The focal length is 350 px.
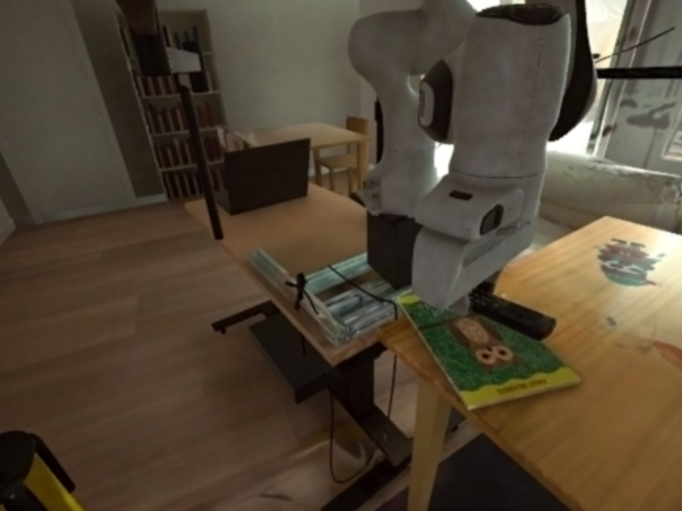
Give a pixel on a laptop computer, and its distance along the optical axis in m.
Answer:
[245,176], 1.340 m

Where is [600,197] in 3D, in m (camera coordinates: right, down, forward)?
(1.260, -0.285, 1.757)

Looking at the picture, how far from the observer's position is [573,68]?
1.175ft

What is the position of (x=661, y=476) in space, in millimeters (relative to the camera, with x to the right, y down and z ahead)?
(261, 180, 296)

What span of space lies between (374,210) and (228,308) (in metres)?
1.591

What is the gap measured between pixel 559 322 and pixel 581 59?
30.5cm

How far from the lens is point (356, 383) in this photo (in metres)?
1.293

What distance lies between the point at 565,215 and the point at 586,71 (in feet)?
5.896

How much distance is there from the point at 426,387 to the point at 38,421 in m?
1.809

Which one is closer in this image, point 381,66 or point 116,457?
point 381,66

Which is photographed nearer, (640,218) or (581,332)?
(581,332)

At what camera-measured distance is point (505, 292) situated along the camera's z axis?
525 millimetres

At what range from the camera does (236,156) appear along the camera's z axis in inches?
49.97

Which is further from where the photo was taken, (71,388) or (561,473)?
(71,388)

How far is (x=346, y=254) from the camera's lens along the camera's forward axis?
1089 mm

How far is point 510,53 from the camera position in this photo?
0.274 m

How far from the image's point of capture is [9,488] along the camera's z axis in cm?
26.9

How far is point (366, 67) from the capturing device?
669 mm

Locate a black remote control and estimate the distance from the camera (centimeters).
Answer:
(537,330), 36.6 centimeters
